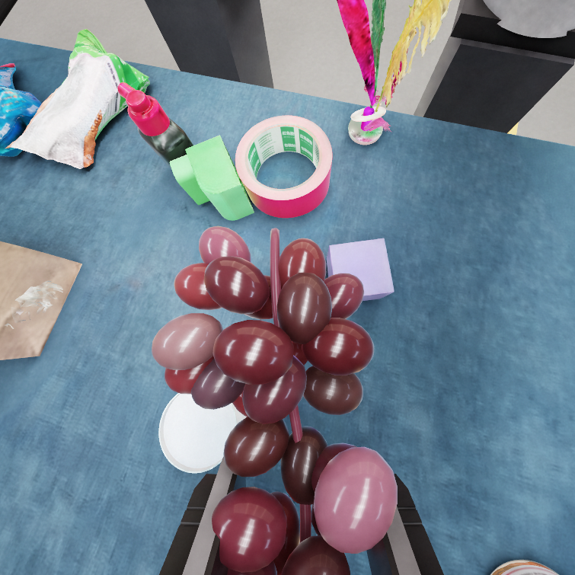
what depth is pixel x=544, y=144 at Answer: 281 mm
How much depth separates the dark red grapes at x=310, y=573 from the red tape roll at x=320, y=153? Answer: 190 mm
I want to know how far the dark red grapes at x=310, y=573 is from the red tape roll at x=320, y=153. Answer: 284 mm
Is pixel x=66, y=481 out past 600 mm from the camera? Answer: nope
Taking depth into account, what's the distance between pixel x=66, y=481 and pixel x=206, y=525? Answer: 301 mm
Depth reading at pixel x=198, y=335? Answer: 81 mm
Range to pixel x=327, y=526? Answer: 60 mm
